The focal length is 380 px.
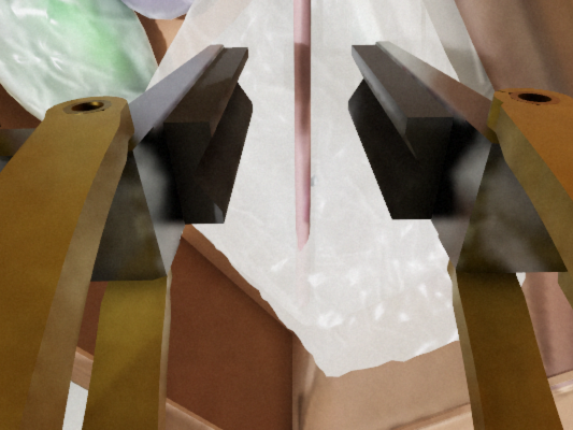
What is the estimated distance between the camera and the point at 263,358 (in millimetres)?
243

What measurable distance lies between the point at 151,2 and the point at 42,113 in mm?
71

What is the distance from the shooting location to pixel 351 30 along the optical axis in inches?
6.10

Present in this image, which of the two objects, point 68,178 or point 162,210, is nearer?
point 68,178

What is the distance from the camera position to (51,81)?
161mm

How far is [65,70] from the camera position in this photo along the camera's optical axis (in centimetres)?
15.7

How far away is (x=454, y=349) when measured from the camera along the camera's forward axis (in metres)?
0.199

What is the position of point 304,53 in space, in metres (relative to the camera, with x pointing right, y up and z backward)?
(0.007, 0.065, -0.152)

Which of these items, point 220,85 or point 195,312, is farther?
point 195,312

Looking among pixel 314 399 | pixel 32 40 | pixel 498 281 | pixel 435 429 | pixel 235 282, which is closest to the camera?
pixel 498 281

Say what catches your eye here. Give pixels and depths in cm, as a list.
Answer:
- pink pen (303, 210): 19.5 cm

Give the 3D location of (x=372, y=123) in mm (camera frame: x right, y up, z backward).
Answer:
(22, 24, -98)

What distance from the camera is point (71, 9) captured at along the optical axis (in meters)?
0.147

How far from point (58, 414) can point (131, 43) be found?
0.559 feet

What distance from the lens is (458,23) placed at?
0.152 meters

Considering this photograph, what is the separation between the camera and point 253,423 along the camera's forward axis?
20.5cm

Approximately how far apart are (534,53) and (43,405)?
137 mm

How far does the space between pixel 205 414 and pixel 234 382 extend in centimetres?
3.0
